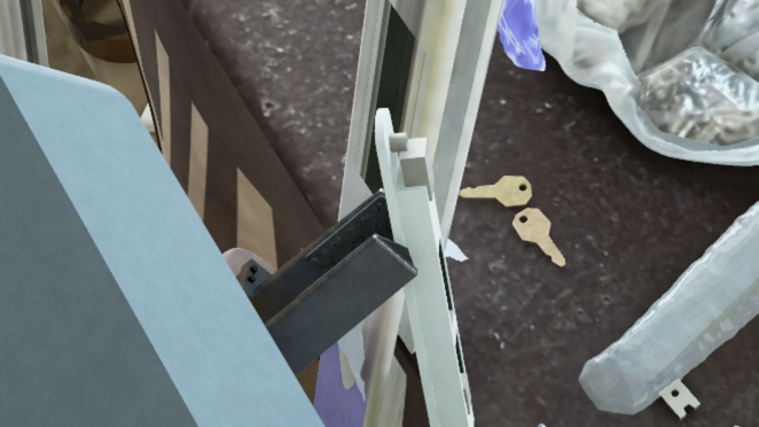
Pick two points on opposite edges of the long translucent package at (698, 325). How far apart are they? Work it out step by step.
True size ≈ 4.3 cm
Edge pixels: (666, 292), (718, 346)
Apparent size = √((718 - 666)² + (346 - 292)²) = 75 px
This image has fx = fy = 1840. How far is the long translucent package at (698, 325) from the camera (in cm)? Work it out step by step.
Distance from the camera = focal length · true size / apparent size = 1840 · 4.3 / 75 = 105.5 cm
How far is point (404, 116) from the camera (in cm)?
87.1
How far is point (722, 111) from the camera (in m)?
1.101
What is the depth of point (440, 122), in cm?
85.6
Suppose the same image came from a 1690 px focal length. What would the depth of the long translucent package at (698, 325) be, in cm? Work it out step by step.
Distance from the camera = focal length · true size / apparent size = 1690 · 4.3 / 75 = 96.9 cm
